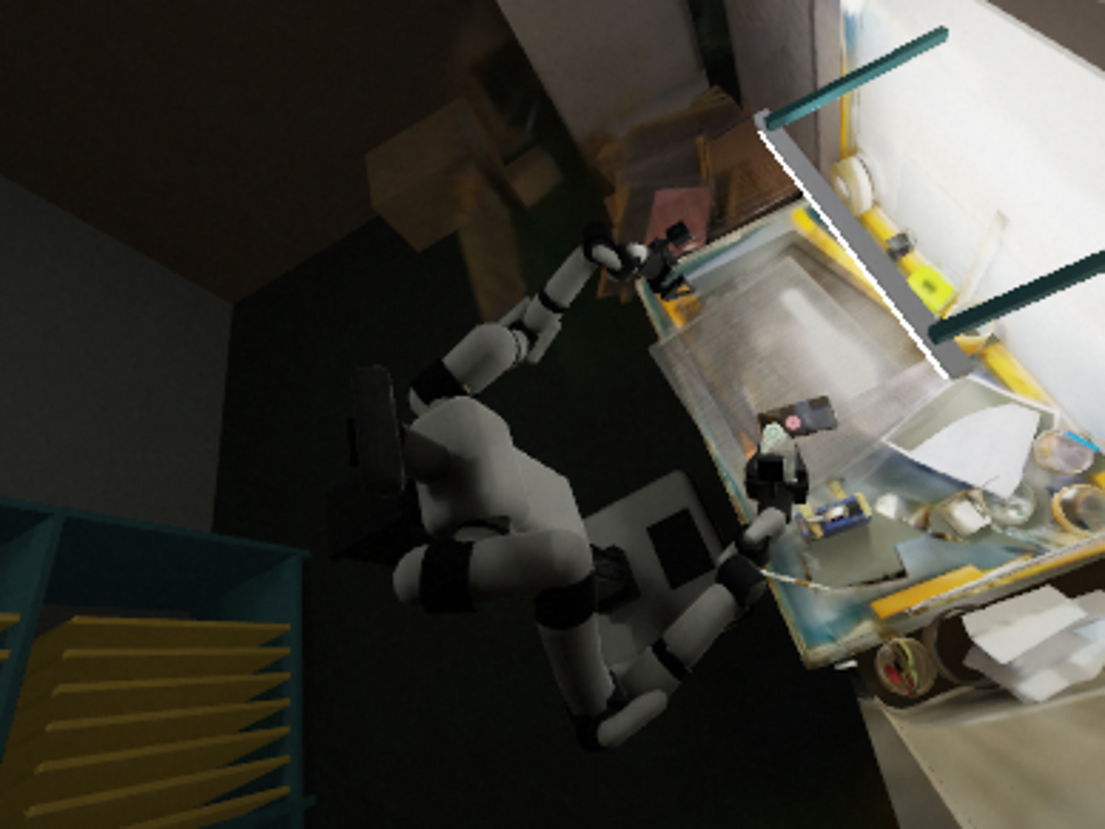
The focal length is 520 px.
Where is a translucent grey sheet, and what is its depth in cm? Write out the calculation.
Location: (804, 348)
Endpoints: (738, 279), (874, 442)
Apparent size = √((874 − 738)² + (442 − 279)²) = 212 px
Actual size ≈ 51.3 cm
Distance = focal length × actual size ÷ apparent size = 520 × 51.3 ÷ 212 = 125.8 cm
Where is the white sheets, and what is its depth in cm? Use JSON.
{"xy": [1075, 642], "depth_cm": 68.0}
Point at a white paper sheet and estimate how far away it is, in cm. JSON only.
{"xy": [961, 448], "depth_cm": 98.9}
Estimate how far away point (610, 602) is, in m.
1.50
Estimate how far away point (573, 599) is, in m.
0.66
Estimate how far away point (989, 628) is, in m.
0.74
